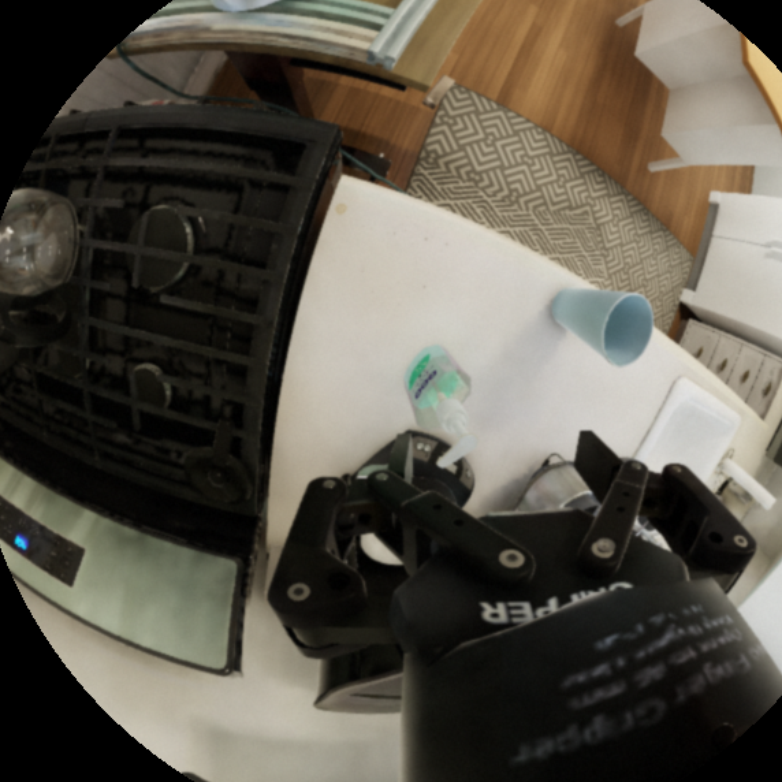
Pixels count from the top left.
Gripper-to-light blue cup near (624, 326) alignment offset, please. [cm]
21.2 cm right and 4.7 cm up

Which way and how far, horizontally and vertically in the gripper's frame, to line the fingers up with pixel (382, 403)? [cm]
10.5 cm left and 6.8 cm down

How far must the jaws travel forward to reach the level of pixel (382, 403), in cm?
24.5 cm

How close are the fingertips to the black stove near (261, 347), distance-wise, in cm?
28.3 cm

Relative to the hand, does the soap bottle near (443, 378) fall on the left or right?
Left

